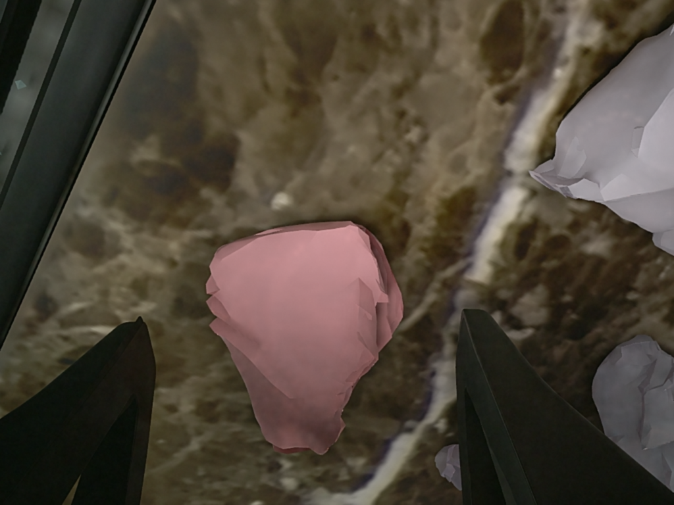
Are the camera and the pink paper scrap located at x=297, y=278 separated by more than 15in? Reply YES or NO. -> NO.
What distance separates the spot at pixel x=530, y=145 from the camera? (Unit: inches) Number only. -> 5.8
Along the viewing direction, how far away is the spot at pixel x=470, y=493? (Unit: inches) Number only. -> 5.3
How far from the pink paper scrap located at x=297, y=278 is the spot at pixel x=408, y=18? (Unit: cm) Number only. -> 5.2
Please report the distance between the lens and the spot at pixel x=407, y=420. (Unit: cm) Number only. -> 19.1
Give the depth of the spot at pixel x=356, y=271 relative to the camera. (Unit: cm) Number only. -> 14.9
